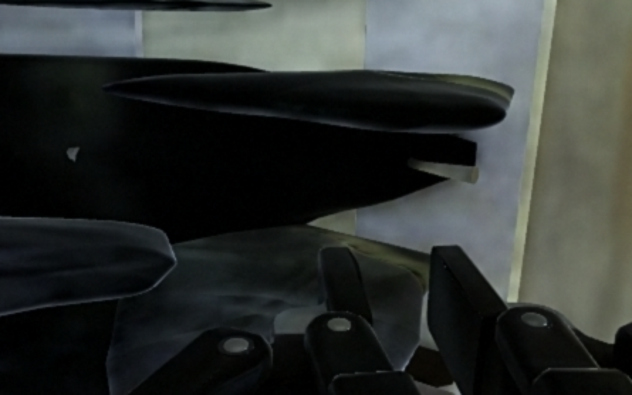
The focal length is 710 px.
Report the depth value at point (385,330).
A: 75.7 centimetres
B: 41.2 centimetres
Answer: B
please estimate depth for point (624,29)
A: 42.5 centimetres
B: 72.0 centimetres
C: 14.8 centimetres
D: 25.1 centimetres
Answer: A
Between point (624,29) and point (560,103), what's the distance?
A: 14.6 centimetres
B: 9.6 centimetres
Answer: A
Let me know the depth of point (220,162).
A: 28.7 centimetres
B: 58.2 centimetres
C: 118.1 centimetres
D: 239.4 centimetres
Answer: B
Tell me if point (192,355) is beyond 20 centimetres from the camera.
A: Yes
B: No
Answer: B
